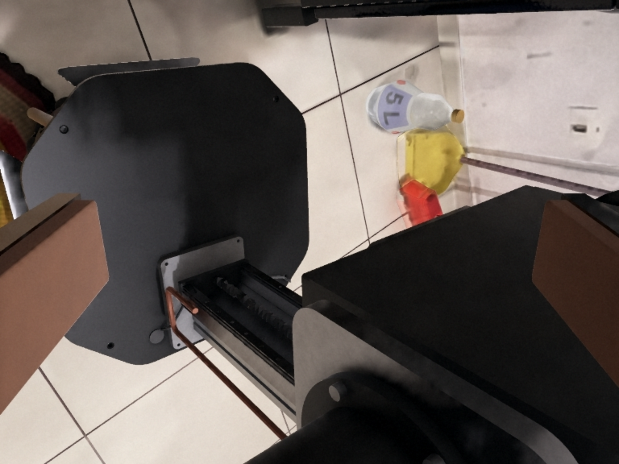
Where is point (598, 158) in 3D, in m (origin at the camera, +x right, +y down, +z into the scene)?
(0.834, -0.213, 1.472)

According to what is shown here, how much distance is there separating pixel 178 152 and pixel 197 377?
804 mm

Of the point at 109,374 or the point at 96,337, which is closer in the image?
the point at 96,337

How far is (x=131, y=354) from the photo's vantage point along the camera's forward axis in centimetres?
92.8

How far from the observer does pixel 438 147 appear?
1.792 meters

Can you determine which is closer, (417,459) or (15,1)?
(417,459)

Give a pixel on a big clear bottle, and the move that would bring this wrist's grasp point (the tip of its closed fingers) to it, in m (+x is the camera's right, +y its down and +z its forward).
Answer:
[388,112], offset (0.224, -0.342, 1.363)

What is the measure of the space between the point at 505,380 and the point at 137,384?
123.2cm

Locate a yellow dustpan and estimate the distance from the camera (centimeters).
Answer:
(446, 154), 180.9 centimeters

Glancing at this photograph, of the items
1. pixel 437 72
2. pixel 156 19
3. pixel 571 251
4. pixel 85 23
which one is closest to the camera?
pixel 571 251

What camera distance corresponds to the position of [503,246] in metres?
0.432

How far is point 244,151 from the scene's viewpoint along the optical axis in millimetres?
953

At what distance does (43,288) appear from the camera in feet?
0.222

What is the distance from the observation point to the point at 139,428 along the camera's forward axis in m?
1.377

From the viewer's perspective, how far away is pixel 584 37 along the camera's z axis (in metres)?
1.333

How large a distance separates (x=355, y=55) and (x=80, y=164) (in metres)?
0.938

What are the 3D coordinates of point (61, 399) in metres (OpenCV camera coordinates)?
(-0.587, 0.396, 1.208)

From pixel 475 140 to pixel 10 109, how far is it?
55.43 inches

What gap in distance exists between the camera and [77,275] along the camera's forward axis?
0.077 m
